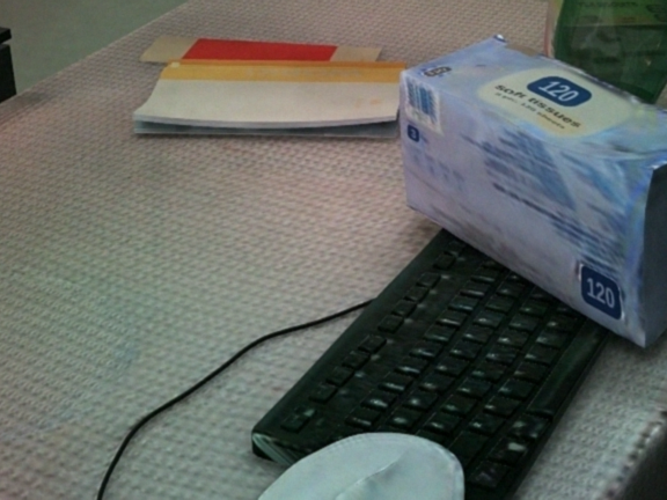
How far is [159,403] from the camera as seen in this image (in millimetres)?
826

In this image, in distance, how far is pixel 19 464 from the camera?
2.553 ft

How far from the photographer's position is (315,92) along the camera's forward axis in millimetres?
1213

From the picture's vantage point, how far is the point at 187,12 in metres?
1.429

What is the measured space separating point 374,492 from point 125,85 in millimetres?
641

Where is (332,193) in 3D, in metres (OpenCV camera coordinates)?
(0.000, -0.041, 1.060)

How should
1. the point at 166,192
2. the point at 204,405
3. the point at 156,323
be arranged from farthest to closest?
1. the point at 166,192
2. the point at 156,323
3. the point at 204,405

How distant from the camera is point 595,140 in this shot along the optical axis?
0.837 metres

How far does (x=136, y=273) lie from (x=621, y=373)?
0.327m

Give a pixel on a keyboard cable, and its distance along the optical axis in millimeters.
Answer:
[250,345], 872 millimeters

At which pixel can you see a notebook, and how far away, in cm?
(195,100), 120.2 cm

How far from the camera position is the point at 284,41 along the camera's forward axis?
4.426ft

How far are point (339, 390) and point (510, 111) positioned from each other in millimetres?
205

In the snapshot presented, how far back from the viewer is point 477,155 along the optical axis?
896 millimetres

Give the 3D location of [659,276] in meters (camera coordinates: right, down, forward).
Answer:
(0.188, 0.015, 0.831)

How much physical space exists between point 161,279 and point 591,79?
12.08 inches

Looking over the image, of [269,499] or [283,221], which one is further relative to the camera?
[283,221]

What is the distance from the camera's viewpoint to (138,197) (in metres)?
1.063

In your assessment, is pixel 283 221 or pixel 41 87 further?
pixel 41 87
